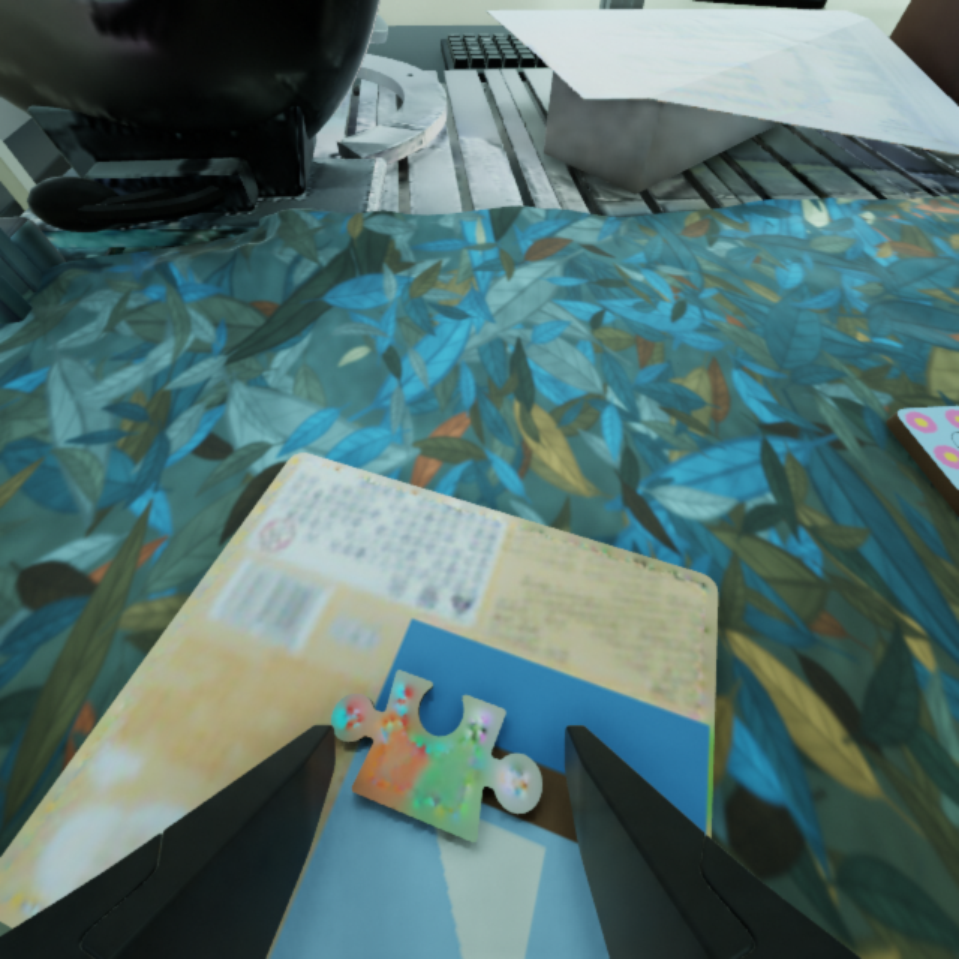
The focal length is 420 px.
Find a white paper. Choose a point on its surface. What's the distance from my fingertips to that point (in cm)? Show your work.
Where the fingertips would meet: pixel (449, 747), depth ≈ 9.2 cm
White paper: pixel (601, 51), depth ≈ 27.0 cm
Ahead = object depth - fingertip depth = 27.0 - 9.2 = 17.8 cm
Right of the fingertips ≈ 8.6 cm
Down from the fingertips ≈ -33.6 cm
Total distance = sqrt(ahead^2 + right^2 + down^2) = sqrt(17.8^2 + 8.6^2 + (-33.6)^2) = 39.0 cm
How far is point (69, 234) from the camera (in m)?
0.225
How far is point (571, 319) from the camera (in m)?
0.201
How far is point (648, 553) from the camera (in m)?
0.137
